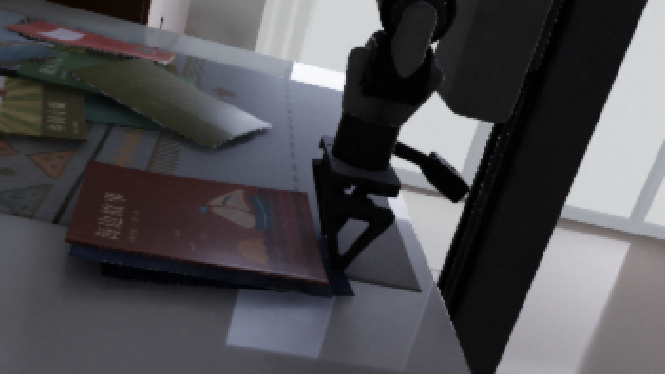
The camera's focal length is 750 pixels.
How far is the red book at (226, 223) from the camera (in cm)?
69.4
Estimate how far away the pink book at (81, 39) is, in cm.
113.5
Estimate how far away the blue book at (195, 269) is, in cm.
63.2
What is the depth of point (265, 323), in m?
0.620
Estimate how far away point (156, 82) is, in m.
1.050
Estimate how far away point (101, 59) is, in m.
1.095
